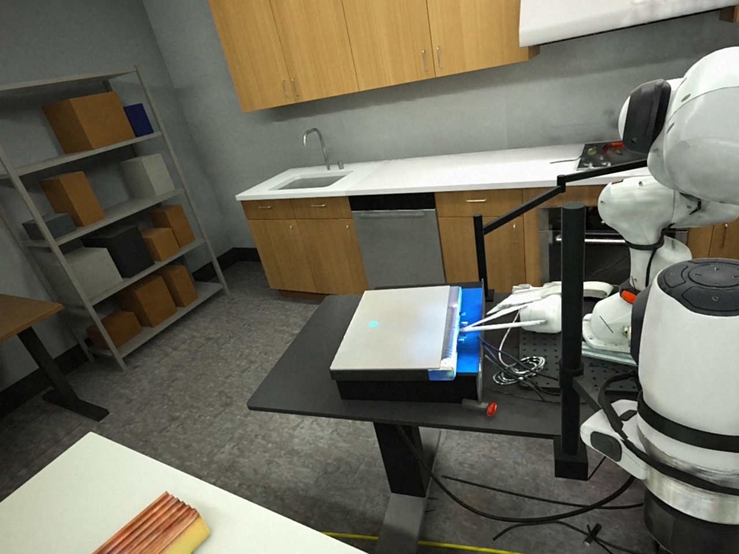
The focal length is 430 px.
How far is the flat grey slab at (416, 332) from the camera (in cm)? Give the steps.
Actual size ≈ 29.9 cm
Opposite edges: (346, 332), (458, 332)
Apparent size = 458 − 346 = 112 px
Distance from the camera = focal length × actual size ÷ apparent size = 430 × 29.9 ÷ 112 = 114.8 cm
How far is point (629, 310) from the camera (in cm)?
99.1
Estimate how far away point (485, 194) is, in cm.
218.7
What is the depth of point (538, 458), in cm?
172.4
